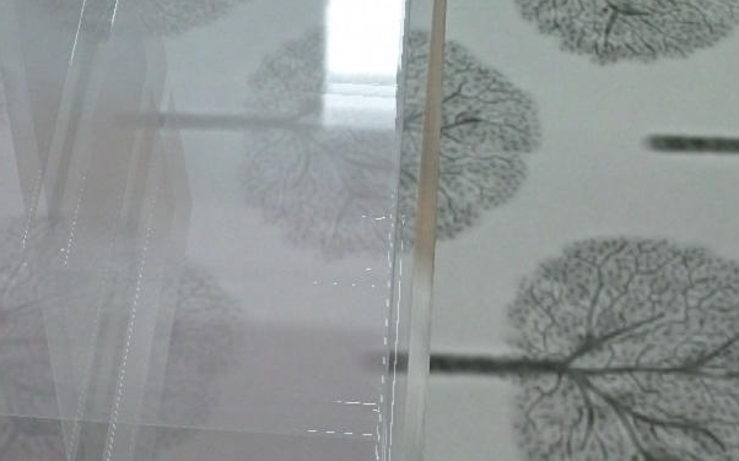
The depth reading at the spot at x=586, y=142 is 22 cm.
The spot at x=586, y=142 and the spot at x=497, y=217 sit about 2 cm from each other.
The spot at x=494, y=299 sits 20 cm from the camera.
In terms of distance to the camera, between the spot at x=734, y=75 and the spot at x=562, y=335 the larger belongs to the spot at x=734, y=75.
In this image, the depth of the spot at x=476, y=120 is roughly 22 cm.
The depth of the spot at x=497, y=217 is 21 cm.
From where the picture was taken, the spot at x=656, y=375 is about 20 cm away.
